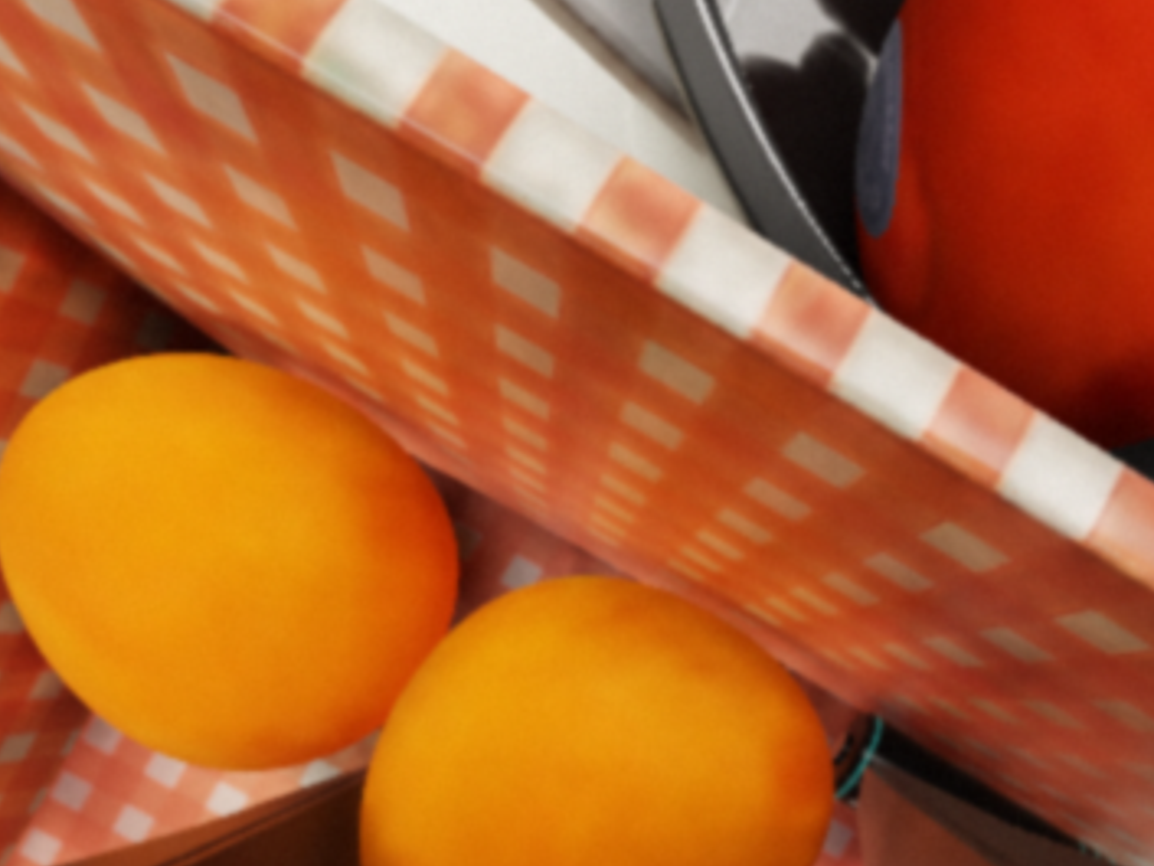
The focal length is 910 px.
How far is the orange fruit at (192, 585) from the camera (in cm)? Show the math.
Actual span: about 4.4 cm
Edges: (101, 715), (329, 393)
Apparent span = sqrt((329 - 101)^2 + (715 - 393)^2) = 395 px
Depth = focal length * actual span / apparent span = 910 * 4.4 / 395 = 10.1 cm
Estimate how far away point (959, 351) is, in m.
0.102
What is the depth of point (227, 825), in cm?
8.8
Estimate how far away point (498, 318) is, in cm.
6.2
